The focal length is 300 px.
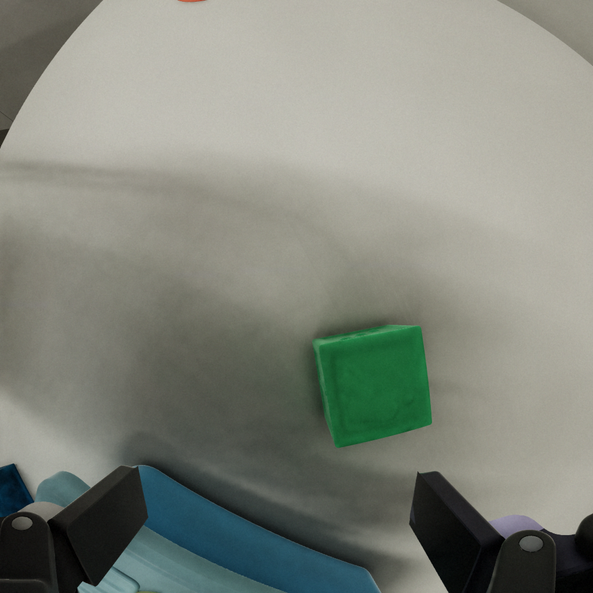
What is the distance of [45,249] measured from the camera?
0.644 feet

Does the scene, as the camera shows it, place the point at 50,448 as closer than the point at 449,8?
Yes

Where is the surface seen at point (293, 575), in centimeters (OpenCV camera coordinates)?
(-0.2, 17.7, 13.4)

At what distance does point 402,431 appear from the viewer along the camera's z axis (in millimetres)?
138

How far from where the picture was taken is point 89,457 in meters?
0.184

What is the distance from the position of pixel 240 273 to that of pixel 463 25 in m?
0.409

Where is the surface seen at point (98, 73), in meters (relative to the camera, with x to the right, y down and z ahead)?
(-0.213, -0.240, 0.211)

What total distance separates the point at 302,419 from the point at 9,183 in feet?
1.213

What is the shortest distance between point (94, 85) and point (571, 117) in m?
0.562

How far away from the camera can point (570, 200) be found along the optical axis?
0.685ft

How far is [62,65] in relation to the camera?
0.213m

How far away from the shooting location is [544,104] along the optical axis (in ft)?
0.718

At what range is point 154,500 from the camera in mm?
144

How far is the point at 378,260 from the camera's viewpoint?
200 millimetres

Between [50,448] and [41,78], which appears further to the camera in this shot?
[41,78]

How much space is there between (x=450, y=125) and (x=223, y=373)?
0.272m
